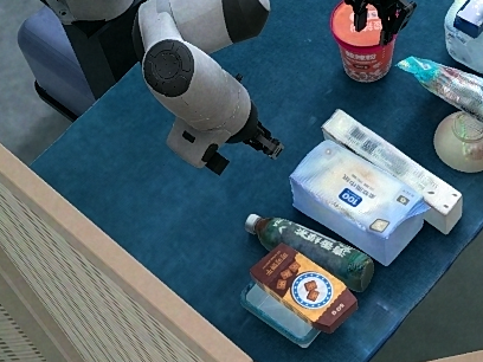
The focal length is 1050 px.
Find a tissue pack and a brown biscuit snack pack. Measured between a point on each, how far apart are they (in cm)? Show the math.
Tissue pack: at (343, 187), depth ≈ 168.7 cm
Brown biscuit snack pack: at (313, 284), depth ≈ 161.7 cm
Gap across the image ≈ 16.3 cm
Depth gap = 168.7 - 161.7 = 7.0 cm
Total distance = √(gap across the image² + depth gap²) = √(16.3² + 7.0²) = 17.7 cm
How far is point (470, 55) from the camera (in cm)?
180.1
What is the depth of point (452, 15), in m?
1.791
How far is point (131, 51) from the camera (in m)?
2.093
